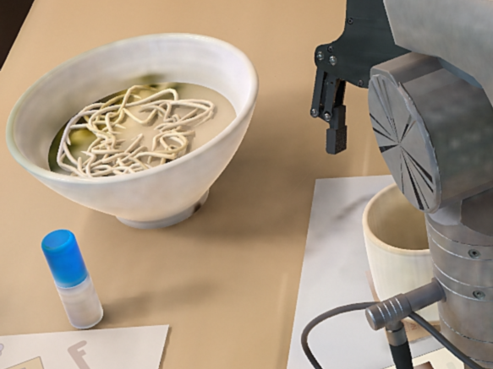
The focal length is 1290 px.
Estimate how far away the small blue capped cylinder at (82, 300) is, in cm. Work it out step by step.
True size ≈ 2.6 cm
Opposite edges: (64, 307), (97, 295)
Size in pixels = √((97 - 64)² + (307 - 295)²) = 35 px
Depth = focal length · true size / size in pixels = 1290 · 2.6 / 35 = 95.8 cm
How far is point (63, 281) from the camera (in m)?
0.954
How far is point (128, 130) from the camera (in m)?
1.068
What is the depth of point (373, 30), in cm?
88.0
